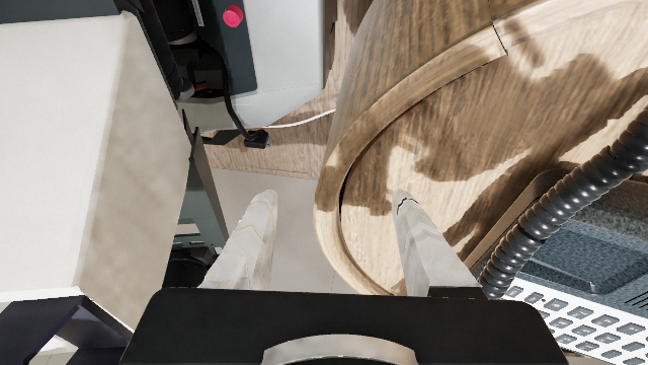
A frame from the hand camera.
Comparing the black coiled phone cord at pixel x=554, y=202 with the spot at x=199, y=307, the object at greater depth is the black coiled phone cord at pixel x=554, y=202.
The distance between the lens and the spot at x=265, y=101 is 61.8 cm.
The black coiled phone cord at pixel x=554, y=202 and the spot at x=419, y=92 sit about 8.1 cm from each other.
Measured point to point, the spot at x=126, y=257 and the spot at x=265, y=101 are 38.7 cm apart.
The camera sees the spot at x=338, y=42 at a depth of 79.3 cm.
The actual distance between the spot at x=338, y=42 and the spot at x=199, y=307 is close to 77.2 cm.
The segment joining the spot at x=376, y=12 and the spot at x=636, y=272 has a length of 22.1 cm.
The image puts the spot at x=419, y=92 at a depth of 17.5 cm.
